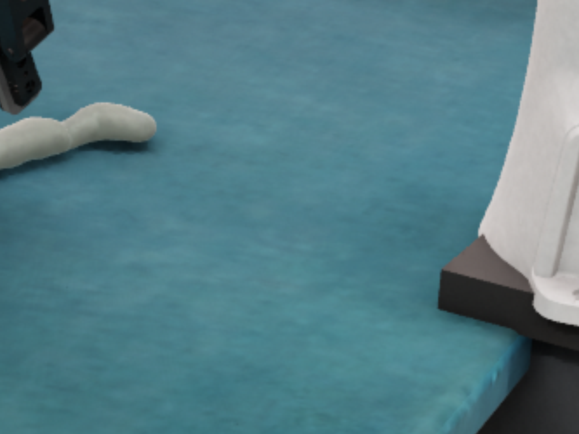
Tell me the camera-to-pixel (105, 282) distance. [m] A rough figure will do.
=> 1.8 m.
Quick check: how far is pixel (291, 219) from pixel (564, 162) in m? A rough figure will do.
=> 0.2 m.
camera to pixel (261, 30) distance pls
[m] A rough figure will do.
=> 2.1 m.
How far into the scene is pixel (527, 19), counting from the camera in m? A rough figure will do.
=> 2.2 m.
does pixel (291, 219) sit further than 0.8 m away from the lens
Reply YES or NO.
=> YES.
